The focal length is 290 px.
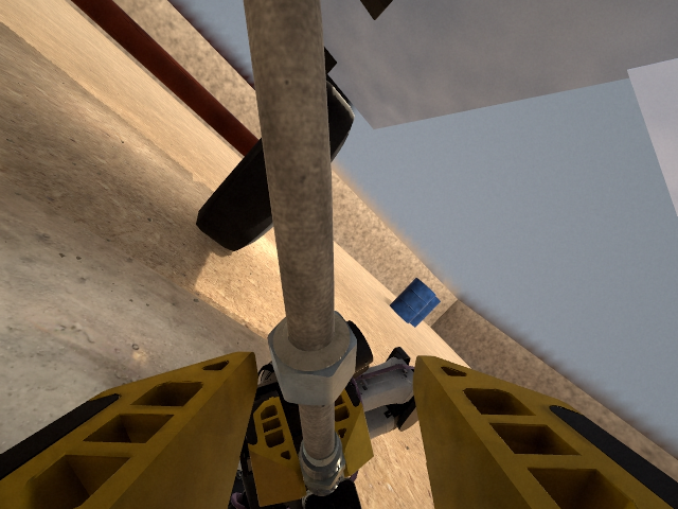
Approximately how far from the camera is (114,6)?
1.23 metres

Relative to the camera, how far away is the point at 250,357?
3.49 inches

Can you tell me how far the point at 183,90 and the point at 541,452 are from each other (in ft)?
5.62

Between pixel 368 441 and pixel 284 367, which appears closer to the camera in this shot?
pixel 284 367

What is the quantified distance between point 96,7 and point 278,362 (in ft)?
5.93

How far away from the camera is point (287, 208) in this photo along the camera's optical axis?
6.5 centimetres

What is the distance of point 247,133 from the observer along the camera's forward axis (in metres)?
1.50

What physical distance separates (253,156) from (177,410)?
1.19 meters

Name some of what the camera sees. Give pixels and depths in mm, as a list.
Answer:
- grey pipe fitting [334, 470]: 145 mm
- large silver nut [305, 382]: 90 mm
- long grey rod [289, 88]: 56 mm

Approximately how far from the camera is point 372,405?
44.3cm

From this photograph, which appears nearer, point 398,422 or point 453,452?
point 453,452

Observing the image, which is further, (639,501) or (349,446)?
(349,446)

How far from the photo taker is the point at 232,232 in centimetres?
130.9

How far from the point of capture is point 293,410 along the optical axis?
0.776 ft

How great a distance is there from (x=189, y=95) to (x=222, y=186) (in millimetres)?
543

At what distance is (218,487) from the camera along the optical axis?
70 mm

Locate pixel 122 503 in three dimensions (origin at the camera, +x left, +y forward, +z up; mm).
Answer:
(30, 40, -34)

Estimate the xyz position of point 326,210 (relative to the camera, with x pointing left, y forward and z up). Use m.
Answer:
(0.003, 0.069, 0.010)
